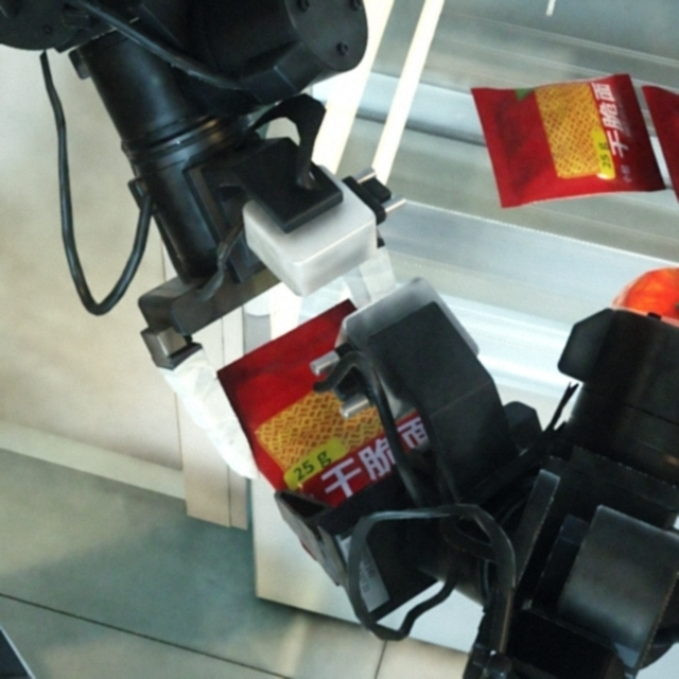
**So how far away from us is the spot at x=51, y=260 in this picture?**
150 cm

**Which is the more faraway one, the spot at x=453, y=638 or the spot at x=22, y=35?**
the spot at x=453, y=638

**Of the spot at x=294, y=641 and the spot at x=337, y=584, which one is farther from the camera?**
the spot at x=294, y=641

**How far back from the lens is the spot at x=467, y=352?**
66 cm

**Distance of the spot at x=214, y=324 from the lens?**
151 cm

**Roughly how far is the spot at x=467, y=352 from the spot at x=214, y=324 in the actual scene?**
87 cm

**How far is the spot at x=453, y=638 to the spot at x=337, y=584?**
106 cm

